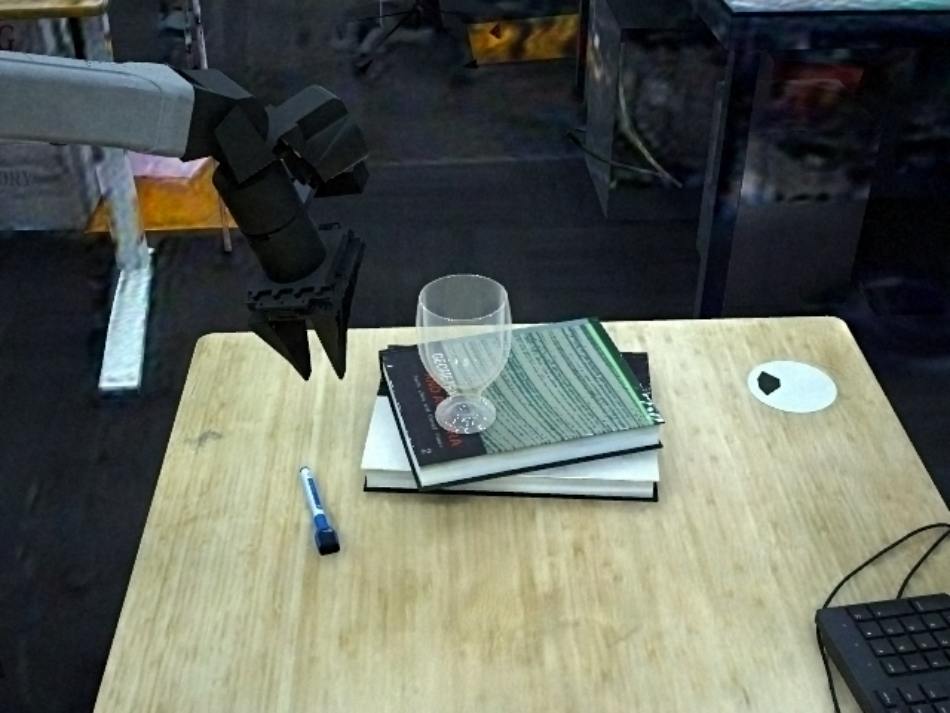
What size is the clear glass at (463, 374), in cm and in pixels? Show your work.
Real size ≈ 14.8 cm
Edge pixels: (463, 275), (463, 433)
Size in pixels = 433 - 275 = 158 px
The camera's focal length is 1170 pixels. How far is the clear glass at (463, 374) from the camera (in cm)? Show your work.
Distance from the camera = focal length × real size / size in pixels = 1170 × 14.8 / 158 = 109.6 cm
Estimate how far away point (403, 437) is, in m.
1.139
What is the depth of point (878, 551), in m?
1.052
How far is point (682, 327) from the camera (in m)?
1.356
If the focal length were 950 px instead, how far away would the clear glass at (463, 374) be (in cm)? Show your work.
Distance from the camera = focal length × real size / size in pixels = 950 × 14.8 / 158 = 89.0 cm
